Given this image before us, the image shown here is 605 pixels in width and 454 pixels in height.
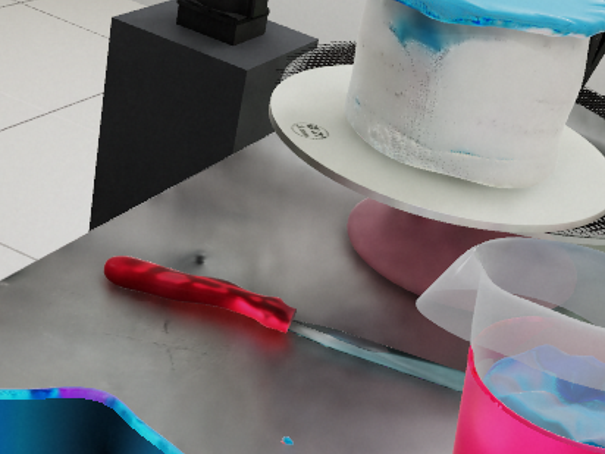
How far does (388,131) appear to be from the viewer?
1.970ft

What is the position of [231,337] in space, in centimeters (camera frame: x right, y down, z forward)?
(-3.8, 6.1, 60.9)

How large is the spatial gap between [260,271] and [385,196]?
14.0 cm

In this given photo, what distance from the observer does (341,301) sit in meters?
0.662

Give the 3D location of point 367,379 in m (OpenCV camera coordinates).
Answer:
(0.036, 0.084, 0.596)

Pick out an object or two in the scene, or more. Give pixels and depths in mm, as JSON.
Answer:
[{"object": "red handled spatula", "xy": [218, 290], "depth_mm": 623}, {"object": "round white cake board", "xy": [363, 168], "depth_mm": 586}]

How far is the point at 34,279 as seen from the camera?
624 millimetres

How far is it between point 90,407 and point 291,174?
408 mm

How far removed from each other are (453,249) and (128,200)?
47.4cm

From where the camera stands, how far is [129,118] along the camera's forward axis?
105.3 centimetres

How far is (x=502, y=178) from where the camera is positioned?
59.5 centimetres

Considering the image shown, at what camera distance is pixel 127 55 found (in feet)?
3.378

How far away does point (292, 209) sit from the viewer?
0.757 meters

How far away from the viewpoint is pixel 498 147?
1.928ft

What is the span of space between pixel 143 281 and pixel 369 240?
16.1 centimetres
